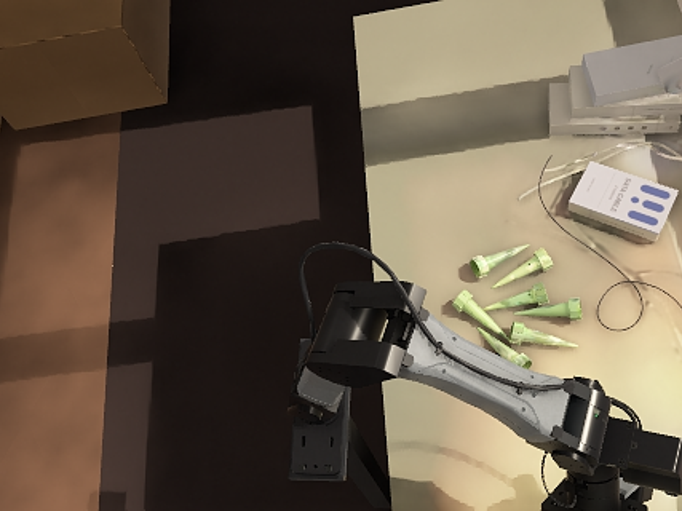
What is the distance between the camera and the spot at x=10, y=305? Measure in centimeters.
Approximately 225cm.
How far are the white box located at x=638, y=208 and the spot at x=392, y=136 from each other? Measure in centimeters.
About 42cm apart.
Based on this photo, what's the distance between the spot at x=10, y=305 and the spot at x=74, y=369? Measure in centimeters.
Close to 30cm.
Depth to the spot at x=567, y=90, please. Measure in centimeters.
It's roughly 133cm from the lens.
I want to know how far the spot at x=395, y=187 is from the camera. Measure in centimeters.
It's 134cm away.
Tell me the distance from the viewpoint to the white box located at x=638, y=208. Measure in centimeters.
Depth: 122cm.
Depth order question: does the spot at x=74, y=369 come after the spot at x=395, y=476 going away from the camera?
yes
